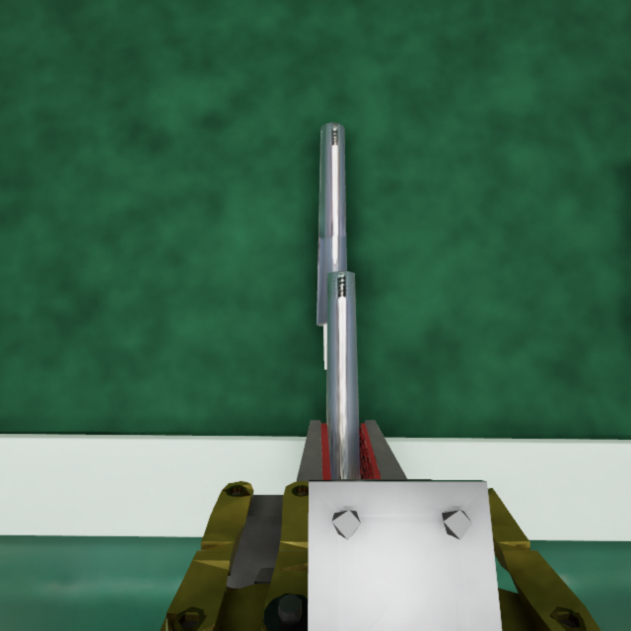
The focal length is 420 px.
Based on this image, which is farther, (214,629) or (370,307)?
(370,307)

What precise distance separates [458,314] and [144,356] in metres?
0.17

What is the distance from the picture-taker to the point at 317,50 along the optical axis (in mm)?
248

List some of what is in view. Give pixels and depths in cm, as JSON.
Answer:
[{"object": "clear tube", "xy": [343, 358], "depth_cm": 18.8}]

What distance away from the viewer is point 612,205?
0.23m

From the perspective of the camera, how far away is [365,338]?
0.729 feet

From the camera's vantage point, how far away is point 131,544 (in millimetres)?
203

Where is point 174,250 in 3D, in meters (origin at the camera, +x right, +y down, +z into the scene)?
(-0.078, -0.036, 0.230)

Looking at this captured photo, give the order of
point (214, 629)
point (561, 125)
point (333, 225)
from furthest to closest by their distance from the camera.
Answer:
point (561, 125), point (333, 225), point (214, 629)

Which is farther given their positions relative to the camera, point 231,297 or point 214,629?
point 231,297

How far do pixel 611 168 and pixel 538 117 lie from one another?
50 mm

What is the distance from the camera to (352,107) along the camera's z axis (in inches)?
9.54

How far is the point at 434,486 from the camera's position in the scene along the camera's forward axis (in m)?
0.06

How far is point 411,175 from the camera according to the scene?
236mm

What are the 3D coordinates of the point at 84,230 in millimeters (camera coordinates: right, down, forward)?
(-128, -47, 231)

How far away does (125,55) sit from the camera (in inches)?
9.74

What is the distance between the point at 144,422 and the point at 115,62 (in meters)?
0.21
